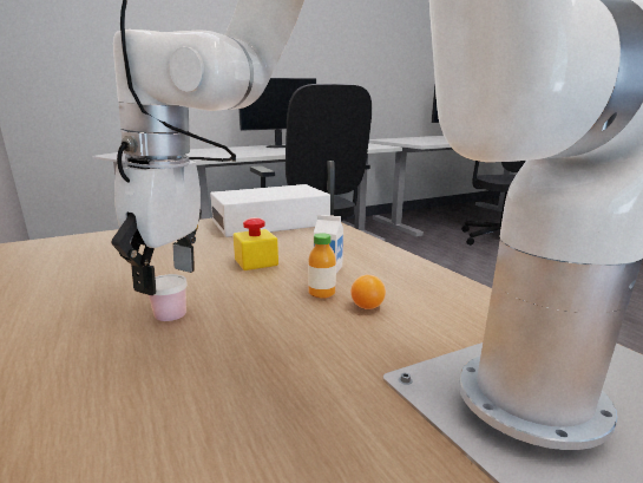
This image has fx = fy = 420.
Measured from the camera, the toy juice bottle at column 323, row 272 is 623 millimetres away.
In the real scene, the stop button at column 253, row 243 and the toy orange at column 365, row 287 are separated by 245 millimetres, point to point.
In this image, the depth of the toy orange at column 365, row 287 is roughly 585 millimetres.
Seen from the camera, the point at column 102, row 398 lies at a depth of 404 millimetres.
